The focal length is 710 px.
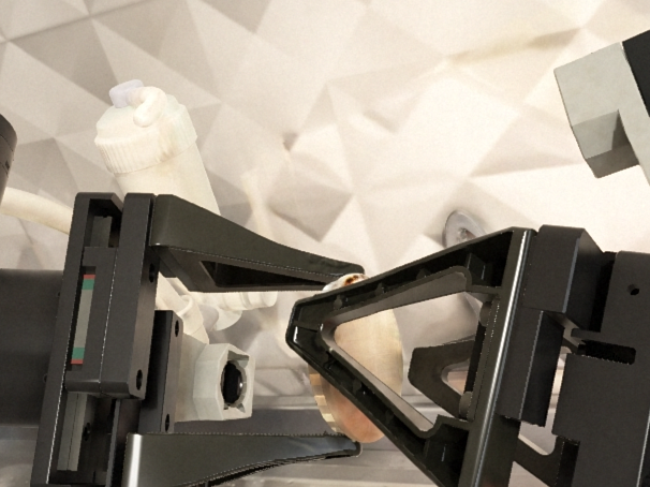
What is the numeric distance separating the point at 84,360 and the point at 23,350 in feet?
0.077

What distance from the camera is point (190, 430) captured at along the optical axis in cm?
72.0

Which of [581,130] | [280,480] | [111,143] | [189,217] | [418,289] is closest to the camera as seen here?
[418,289]

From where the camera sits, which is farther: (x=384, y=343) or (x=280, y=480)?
(x=280, y=480)

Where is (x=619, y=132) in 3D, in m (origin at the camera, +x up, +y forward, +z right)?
(0.032, 0.207, 0.085)

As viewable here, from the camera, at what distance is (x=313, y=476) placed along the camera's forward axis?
2.112 ft

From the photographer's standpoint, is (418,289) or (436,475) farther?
(418,289)

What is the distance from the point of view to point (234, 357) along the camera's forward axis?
0.351 meters

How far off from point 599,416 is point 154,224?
0.488 ft

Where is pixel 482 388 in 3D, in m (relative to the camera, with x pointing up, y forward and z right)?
(-0.031, 0.155, 0.034)

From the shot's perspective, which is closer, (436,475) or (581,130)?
(436,475)

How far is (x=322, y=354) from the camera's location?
199mm

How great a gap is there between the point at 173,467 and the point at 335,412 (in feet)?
0.173

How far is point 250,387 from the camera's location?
342 mm

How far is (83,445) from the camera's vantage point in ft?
0.726

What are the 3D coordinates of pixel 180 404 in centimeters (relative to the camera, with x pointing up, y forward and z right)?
(-7.2, 31.5, -6.5)

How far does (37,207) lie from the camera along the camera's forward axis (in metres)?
0.427

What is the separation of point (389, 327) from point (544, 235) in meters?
0.110

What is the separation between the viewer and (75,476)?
232 millimetres

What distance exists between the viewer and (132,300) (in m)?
0.226

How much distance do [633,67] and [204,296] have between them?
384 millimetres

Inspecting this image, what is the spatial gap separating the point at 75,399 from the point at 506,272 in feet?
0.468

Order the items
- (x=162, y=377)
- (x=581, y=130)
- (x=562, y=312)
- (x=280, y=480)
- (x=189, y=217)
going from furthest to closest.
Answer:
(x=280, y=480)
(x=162, y=377)
(x=189, y=217)
(x=581, y=130)
(x=562, y=312)
